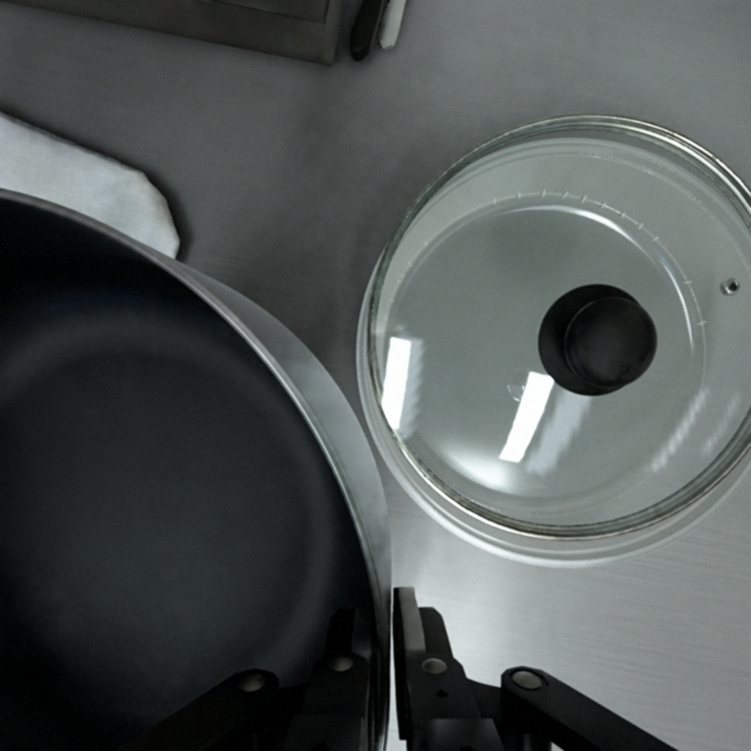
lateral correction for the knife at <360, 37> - Left
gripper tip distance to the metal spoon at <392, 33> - 370 millimetres
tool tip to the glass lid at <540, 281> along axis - 123 millimetres
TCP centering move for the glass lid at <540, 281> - 85 millimetres to the right / 119 millimetres up
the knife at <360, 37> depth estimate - 344 millimetres
